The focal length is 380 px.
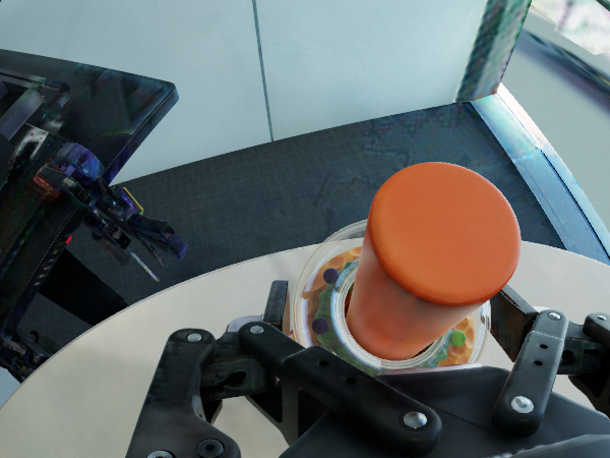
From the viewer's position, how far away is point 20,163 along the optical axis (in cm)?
40.8

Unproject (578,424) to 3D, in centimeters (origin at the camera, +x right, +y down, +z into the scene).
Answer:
(6.3, 4.7, 6.6)

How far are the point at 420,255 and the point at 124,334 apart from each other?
10.21 inches

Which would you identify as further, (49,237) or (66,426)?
(49,237)

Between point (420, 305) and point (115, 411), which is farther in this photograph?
point (115, 411)

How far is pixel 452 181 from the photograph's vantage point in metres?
0.093

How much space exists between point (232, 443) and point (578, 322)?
30.8 centimetres

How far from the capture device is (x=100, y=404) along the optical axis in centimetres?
24.1

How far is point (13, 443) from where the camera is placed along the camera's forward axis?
219mm

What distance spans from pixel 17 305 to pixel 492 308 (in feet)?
1.433

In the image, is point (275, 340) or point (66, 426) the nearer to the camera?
point (275, 340)

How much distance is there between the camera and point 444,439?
7.0cm

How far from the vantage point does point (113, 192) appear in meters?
0.411

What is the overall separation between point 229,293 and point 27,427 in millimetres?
212

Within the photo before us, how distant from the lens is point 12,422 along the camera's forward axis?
0.227 meters

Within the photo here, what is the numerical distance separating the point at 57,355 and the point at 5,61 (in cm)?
68.4

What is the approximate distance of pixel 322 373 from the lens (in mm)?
86

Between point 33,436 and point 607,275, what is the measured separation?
1.681 ft

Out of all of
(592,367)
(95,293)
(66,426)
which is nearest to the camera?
(592,367)

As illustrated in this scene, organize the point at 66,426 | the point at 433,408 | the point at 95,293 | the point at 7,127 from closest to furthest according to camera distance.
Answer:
the point at 433,408, the point at 66,426, the point at 7,127, the point at 95,293

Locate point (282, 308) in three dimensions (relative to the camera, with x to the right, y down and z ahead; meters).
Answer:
(-0.008, 0.027, 0.130)

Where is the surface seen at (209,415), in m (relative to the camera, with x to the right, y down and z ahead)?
(-0.029, 0.057, 0.105)

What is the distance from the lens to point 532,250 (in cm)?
29.0
